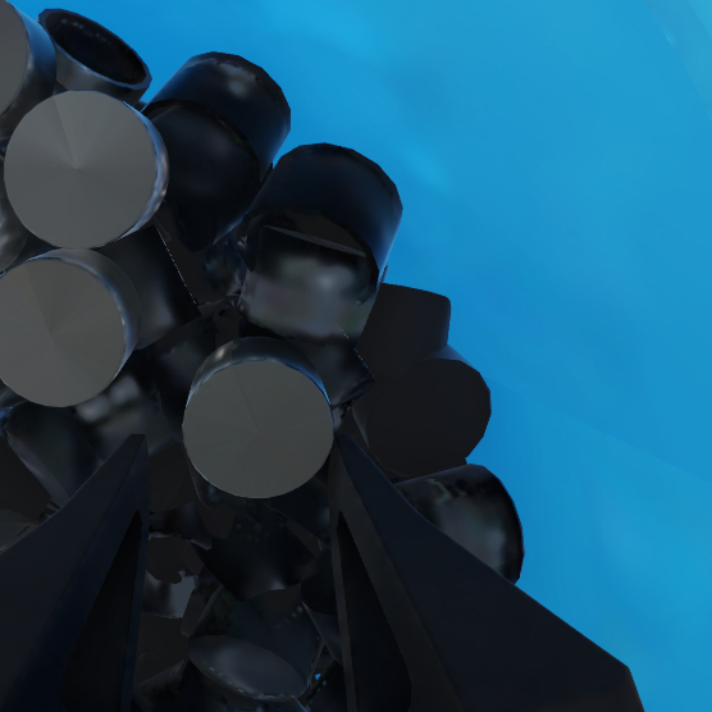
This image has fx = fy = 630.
> Estimate the camera's range to the dark grey cap at pixel (267, 445).
[A] 3 centimetres
[B] 6 centimetres
[C] 11 centimetres
[D] 21 centimetres
[C]
> Is the surface at (220, 616) further back in the scene than the surface at (670, 374)?
[A] No
[B] Yes
[B]
> Can you tell if the surface at (65, 432) is closer to the camera than the surface at (110, 127)?
[A] No
[B] Yes
[A]
> how far away is the surface at (124, 676) from the camera in this shot
[A] 5 centimetres
[B] 9 centimetres
[B]
> i need the depth for the surface at (704, 493)
[A] 18 centimetres
[B] 8 centimetres
[B]
> In the actual world, the surface at (110, 127) is how far from the dark grey cap at pixel (267, 445)?
[A] 2 centimetres
[B] 4 centimetres
[C] 6 centimetres
[C]
